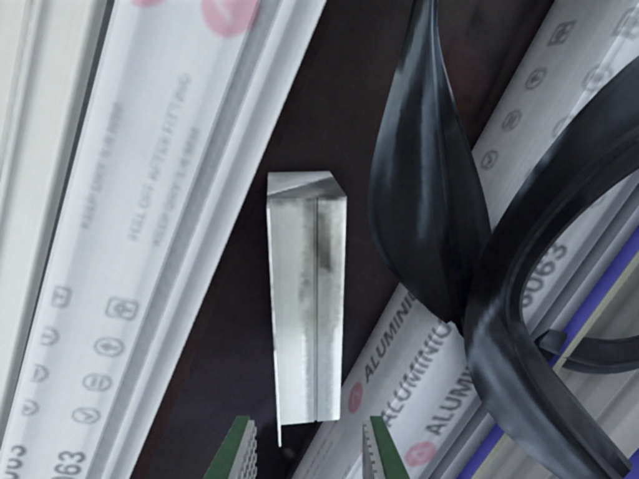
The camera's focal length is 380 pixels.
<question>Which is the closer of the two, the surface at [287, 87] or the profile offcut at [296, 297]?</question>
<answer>surface at [287, 87]</answer>
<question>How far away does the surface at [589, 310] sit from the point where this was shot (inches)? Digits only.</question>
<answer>6.6</answer>
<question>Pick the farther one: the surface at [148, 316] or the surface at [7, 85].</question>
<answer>surface at [148, 316]</answer>
